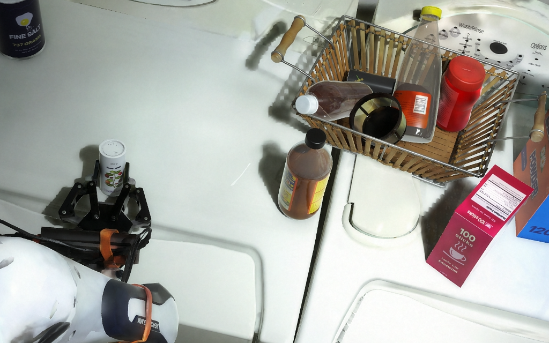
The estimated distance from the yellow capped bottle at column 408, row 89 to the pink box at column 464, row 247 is 1.0ft.
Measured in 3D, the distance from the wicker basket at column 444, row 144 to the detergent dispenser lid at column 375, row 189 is 0.5ft.
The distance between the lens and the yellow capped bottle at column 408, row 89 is 4.3ft.
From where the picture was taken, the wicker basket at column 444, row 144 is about 4.4ft away.
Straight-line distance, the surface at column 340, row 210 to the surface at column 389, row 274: 0.4ft.
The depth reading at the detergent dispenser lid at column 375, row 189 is 4.2ft.
